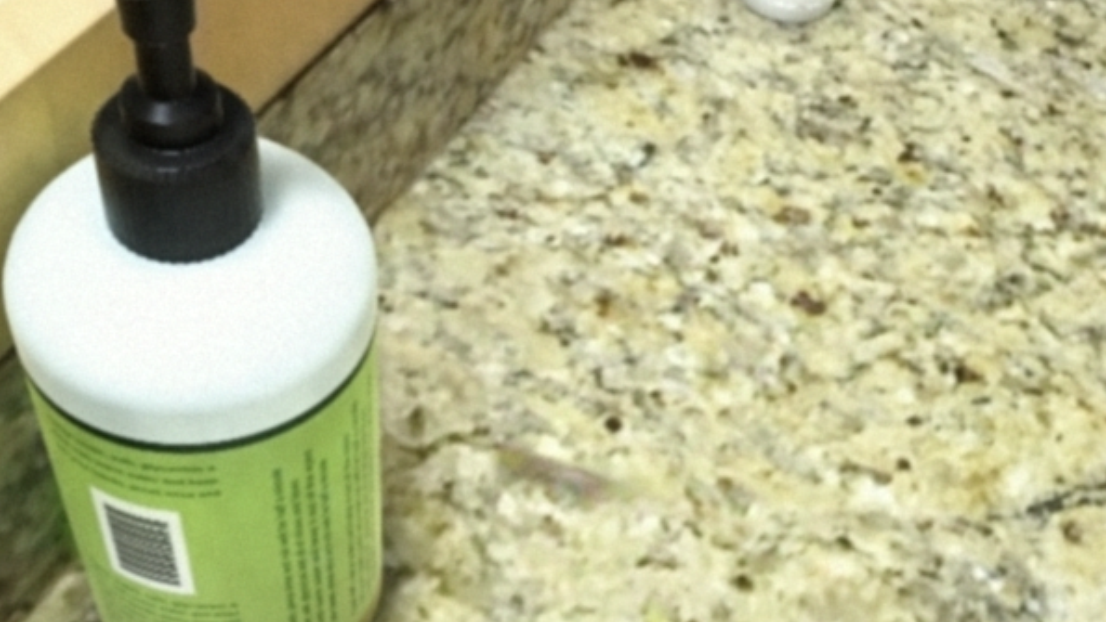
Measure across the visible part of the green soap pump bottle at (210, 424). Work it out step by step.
Actual span ≈ 6.2 cm
Opposite edges: (44, 441), (378, 407)
Apparent span = √((378 - 44)² + (441 - 407)²) = 336 px
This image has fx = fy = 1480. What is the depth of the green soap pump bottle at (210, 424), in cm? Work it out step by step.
Distance from the camera = focal length × actual span / apparent span = 1480 × 6.2 / 336 = 27.3 cm
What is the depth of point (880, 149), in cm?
48.5
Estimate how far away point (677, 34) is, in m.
0.511
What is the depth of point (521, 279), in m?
0.431
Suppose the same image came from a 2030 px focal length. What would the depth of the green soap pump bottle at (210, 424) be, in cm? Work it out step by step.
Distance from the camera = focal length × actual span / apparent span = 2030 × 6.2 / 336 = 37.5 cm
